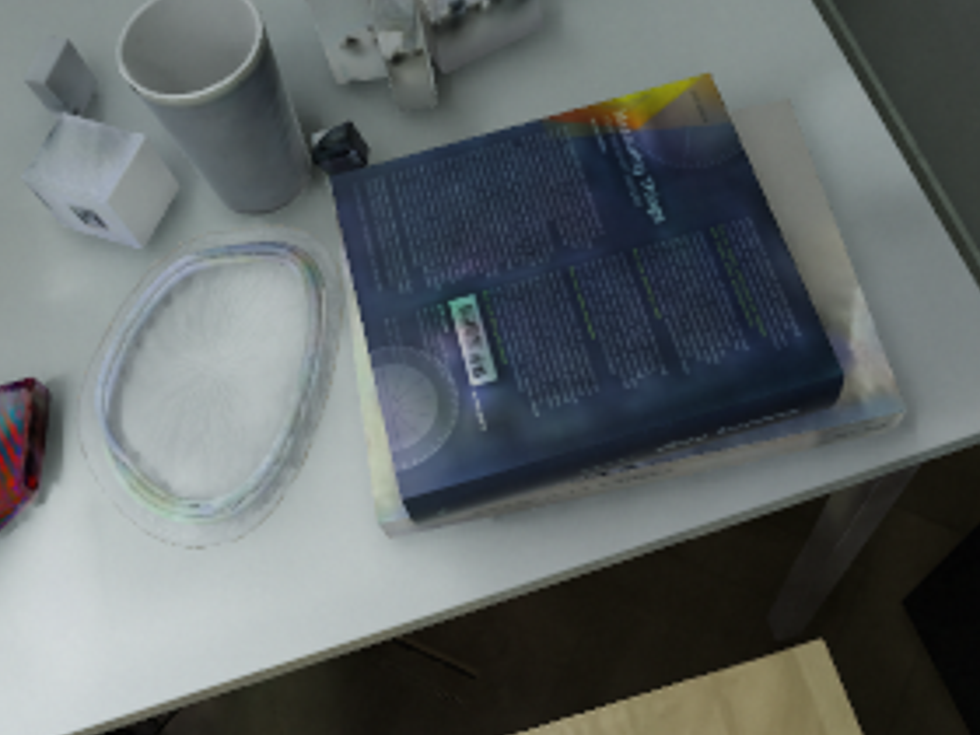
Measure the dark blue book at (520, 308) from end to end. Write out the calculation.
Actual size ≈ 23.9 cm
Opposite edges: (367, 352), (783, 235)
Size in the image = √((783 - 367)² + (352 - 235)²) = 432 px
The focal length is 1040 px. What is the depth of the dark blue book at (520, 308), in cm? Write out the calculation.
Depth = focal length × actual size / size in the image = 1040 × 23.9 / 432 = 57.5 cm
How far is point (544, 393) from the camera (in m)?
0.548
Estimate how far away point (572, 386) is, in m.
0.549
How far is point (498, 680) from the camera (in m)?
1.272
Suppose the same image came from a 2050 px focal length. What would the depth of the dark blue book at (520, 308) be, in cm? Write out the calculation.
Depth = focal length × actual size / size in the image = 2050 × 23.9 / 432 = 113.4 cm
